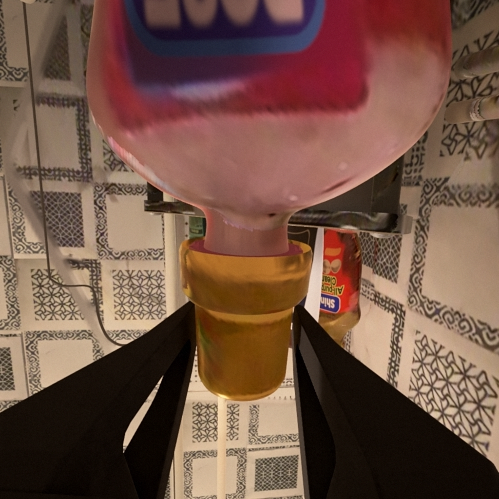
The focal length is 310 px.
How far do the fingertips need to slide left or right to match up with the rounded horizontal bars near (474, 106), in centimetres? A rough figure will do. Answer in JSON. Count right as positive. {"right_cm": 17}
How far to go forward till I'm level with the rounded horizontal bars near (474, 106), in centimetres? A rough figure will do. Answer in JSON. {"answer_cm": 19}
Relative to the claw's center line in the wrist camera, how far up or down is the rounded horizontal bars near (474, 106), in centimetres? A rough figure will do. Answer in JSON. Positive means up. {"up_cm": 6}
